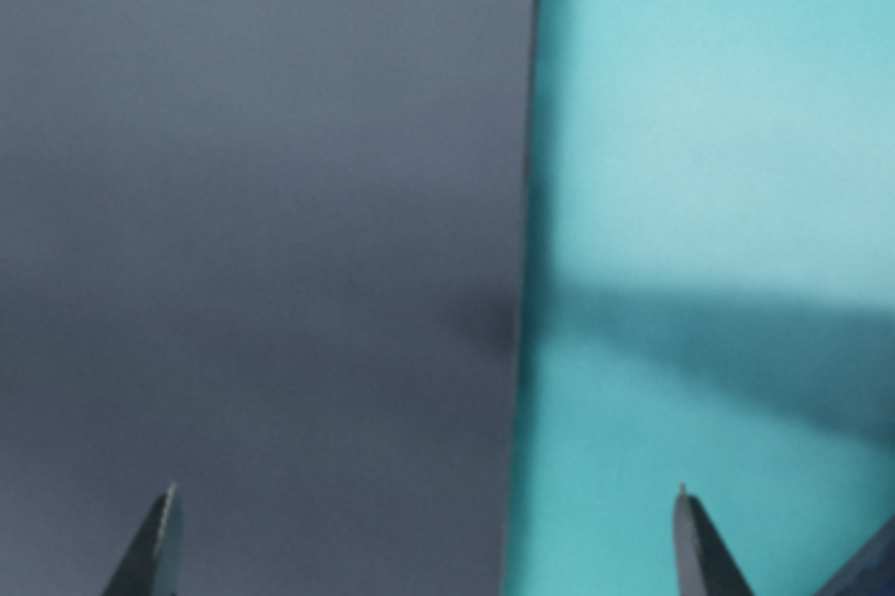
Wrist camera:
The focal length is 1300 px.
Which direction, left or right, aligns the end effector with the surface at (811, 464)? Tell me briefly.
It's right for the surface at (811, 464).

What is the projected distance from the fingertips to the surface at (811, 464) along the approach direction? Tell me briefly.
About 2.1 cm along the axis.

